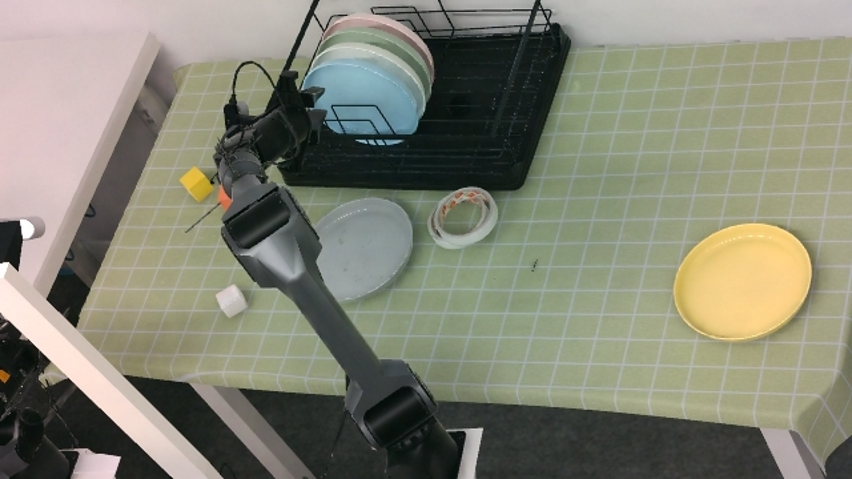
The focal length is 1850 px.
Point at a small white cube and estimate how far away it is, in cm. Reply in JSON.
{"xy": [232, 297], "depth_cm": 275.4}
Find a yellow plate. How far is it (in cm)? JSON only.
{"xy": [716, 289], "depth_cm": 245.6}
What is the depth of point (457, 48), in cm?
291.0
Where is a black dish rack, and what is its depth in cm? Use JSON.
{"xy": [473, 83], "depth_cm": 285.1}
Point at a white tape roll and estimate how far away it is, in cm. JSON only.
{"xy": [451, 238], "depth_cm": 264.7}
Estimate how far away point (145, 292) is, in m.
2.875
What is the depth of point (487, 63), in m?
2.830
